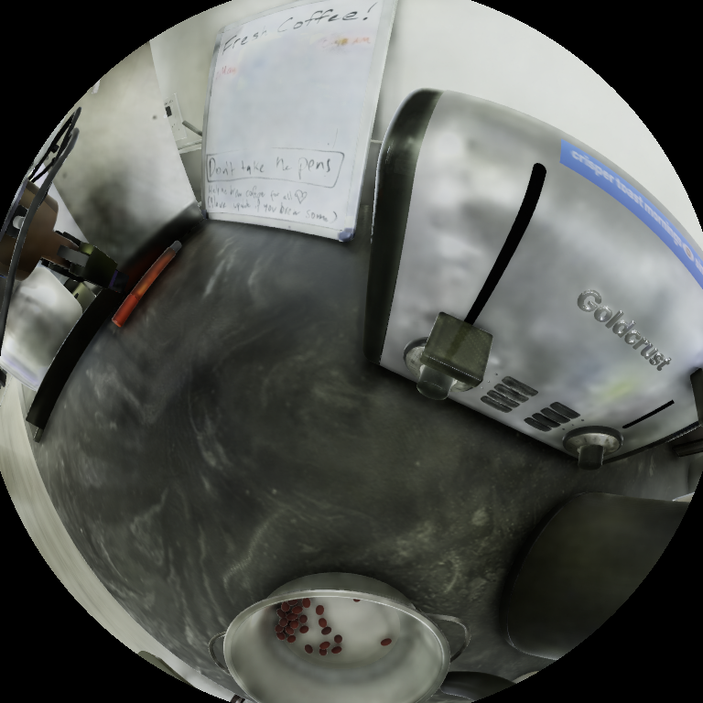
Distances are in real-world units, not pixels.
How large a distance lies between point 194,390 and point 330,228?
23.5 cm

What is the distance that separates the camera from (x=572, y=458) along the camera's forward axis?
15.9cm

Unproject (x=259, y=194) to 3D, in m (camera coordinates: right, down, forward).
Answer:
(-0.126, -0.215, 0.290)

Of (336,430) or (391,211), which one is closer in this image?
(391,211)

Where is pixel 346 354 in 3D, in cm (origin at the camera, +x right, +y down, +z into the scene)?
(-0.4, 0.3, 21.5)

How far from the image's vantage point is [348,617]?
0.347 feet

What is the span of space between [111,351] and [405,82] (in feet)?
1.600

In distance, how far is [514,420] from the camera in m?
0.158

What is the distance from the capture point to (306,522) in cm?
14.7

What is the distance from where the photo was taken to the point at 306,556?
13.3 cm

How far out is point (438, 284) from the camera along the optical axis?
108 millimetres

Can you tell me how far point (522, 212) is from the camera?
0.207 ft

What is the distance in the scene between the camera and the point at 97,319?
0.722ft

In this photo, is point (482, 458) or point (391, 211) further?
point (482, 458)

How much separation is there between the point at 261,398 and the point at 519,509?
227 mm

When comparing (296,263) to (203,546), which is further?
(296,263)

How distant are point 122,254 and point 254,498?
338 millimetres
